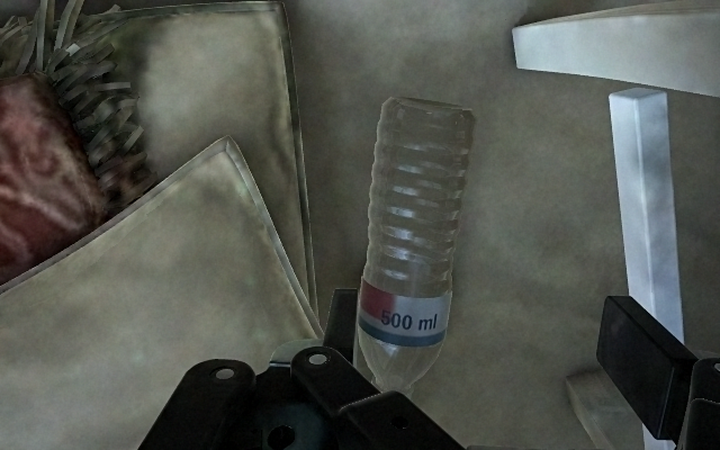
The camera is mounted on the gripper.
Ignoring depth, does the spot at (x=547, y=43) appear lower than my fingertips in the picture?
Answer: No.
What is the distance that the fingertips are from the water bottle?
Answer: It's 15.8 cm.
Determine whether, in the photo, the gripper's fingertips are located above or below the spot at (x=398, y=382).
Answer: The gripper's fingertips appear above the spot at (x=398, y=382) in the photo.
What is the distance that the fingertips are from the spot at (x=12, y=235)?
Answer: It's 21.8 cm.
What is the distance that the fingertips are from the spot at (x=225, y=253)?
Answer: It's 12.4 cm.
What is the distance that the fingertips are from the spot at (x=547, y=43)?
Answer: It's 19.1 cm.
